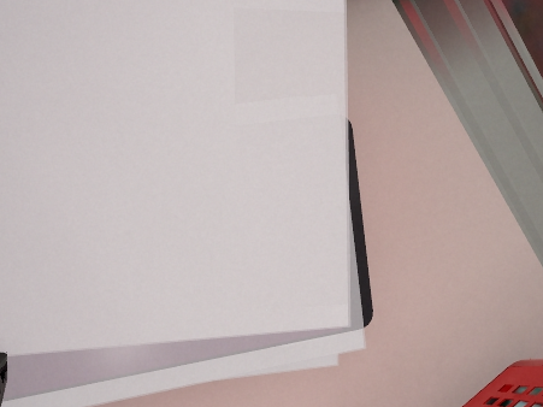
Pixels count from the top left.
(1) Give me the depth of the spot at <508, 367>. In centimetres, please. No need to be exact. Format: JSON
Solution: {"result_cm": 35}
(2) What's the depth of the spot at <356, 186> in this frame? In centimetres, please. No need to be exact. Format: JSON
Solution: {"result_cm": 28}
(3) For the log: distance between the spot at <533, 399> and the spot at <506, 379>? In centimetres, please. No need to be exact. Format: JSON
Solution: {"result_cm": 3}
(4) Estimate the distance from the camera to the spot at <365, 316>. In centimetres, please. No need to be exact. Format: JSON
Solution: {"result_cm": 28}
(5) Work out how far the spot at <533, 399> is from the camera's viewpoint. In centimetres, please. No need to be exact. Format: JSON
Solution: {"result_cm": 31}
